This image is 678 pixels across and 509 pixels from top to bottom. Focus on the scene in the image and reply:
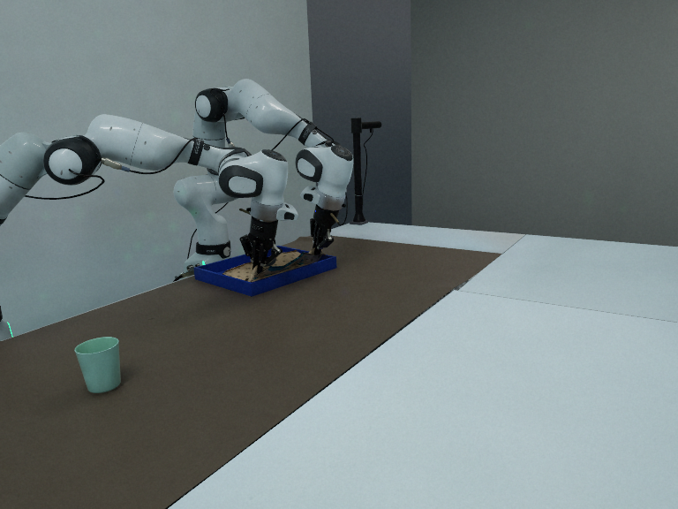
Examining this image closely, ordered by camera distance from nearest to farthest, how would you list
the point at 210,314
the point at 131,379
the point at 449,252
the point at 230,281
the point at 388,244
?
the point at 131,379
the point at 210,314
the point at 230,281
the point at 449,252
the point at 388,244

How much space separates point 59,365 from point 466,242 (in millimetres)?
1440

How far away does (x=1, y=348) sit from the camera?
3.972 feet

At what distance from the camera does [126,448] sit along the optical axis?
2.677ft

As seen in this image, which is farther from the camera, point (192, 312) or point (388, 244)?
point (388, 244)

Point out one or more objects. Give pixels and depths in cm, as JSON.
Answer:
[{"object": "box", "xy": [213, 273], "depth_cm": 160.7}, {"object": "green cup", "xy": [95, 354], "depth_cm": 95.8}]

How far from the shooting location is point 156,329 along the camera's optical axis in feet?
4.228

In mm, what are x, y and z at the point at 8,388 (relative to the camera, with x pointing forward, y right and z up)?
(1022, -637, -258)

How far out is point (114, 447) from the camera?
32.26 inches

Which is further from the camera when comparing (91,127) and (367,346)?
(91,127)

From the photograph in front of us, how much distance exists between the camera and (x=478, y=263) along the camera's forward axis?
1733mm

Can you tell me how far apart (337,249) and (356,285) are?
1.491 ft

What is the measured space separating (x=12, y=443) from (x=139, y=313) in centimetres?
57.9

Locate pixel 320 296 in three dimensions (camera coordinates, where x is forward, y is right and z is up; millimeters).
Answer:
(1477, -53, -117)

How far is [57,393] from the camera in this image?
994mm

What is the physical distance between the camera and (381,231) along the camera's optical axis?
2.295m

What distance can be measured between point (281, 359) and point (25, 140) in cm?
77.7

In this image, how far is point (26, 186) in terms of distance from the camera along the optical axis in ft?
4.104
